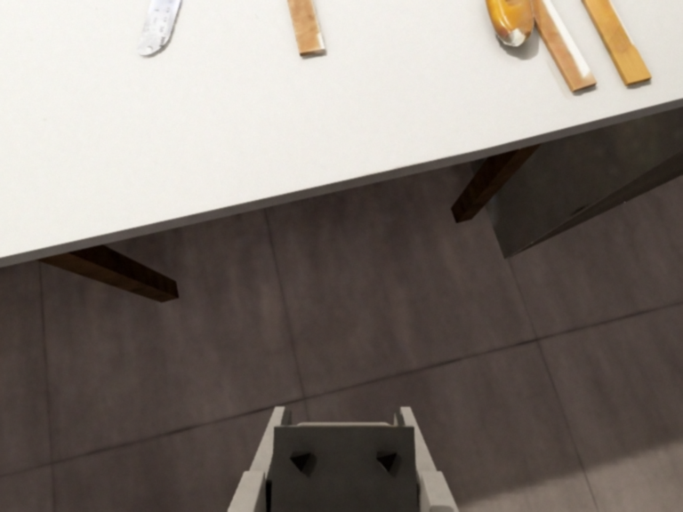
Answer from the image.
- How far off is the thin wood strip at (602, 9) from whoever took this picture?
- 13.9 inches, roughly.
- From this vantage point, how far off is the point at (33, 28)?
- Somewhere near 13.7 inches.
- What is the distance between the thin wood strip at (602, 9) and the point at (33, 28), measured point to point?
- It comes to 19.1 inches.
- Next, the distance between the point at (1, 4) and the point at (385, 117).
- roughly 13.6 inches
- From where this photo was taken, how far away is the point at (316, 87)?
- The depth is 13.2 inches.
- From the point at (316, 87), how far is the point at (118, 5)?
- I'd say 7.5 inches.
